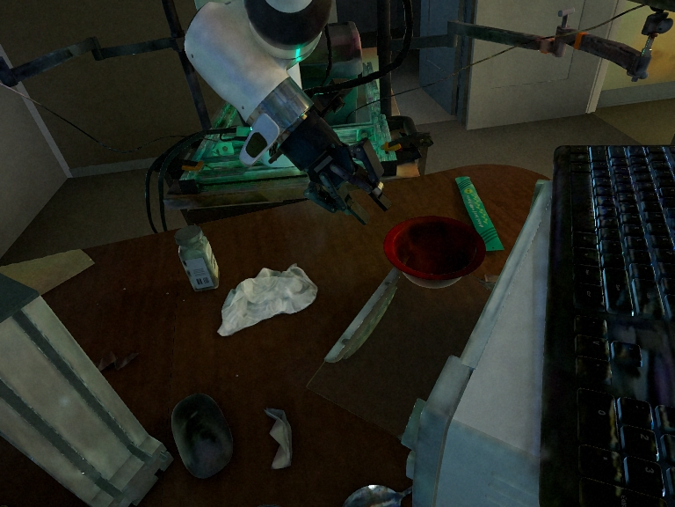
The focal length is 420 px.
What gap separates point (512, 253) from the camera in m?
0.40

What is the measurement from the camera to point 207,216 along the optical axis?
1.03m

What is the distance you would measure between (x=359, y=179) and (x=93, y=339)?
18.77 inches

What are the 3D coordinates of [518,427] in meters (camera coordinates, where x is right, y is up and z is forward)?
(0.116, -0.111, 0.266)

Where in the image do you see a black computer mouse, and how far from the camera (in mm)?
[196, 428], 470 mm

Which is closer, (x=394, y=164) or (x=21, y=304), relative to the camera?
(x=21, y=304)

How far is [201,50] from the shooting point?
20.49 inches

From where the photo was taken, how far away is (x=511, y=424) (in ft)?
0.88

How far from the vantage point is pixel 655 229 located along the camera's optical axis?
1.218 feet

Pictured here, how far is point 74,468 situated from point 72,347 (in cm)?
12.4

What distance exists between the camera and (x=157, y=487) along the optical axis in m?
0.46

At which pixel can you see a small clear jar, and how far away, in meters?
[195,267], 0.670 meters

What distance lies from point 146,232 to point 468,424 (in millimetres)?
2326

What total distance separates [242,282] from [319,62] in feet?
2.22

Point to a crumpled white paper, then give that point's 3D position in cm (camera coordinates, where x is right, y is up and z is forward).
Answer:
(272, 301), at (-10.3, -7.5, 65.2)

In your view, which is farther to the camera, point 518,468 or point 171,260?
point 171,260

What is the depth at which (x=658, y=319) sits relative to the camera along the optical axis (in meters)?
0.30

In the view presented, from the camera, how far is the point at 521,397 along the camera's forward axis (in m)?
0.28

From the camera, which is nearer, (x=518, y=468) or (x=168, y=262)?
(x=518, y=468)

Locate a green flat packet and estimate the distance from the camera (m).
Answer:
(464, 182), 0.873 m

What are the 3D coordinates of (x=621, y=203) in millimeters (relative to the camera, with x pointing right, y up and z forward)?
(279, 49, 408)
